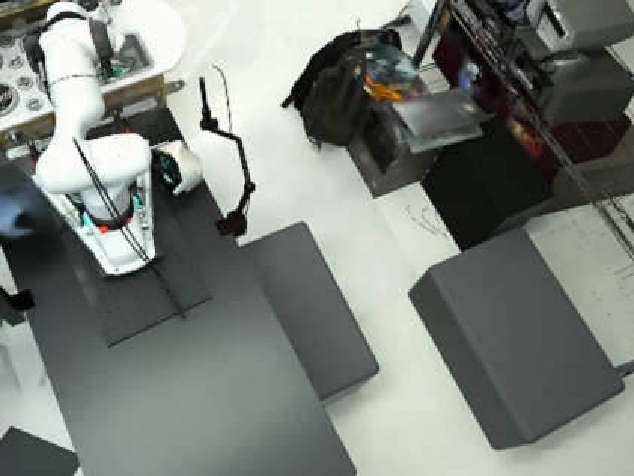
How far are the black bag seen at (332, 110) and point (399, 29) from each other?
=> 0.89 m
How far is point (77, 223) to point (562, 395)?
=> 1.67 m
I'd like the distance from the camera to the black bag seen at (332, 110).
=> 2.55 m
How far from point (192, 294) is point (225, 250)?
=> 0.16 m
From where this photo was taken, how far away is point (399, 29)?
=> 3.17 m
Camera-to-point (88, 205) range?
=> 1.57 m
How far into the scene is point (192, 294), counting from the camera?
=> 1.78 m
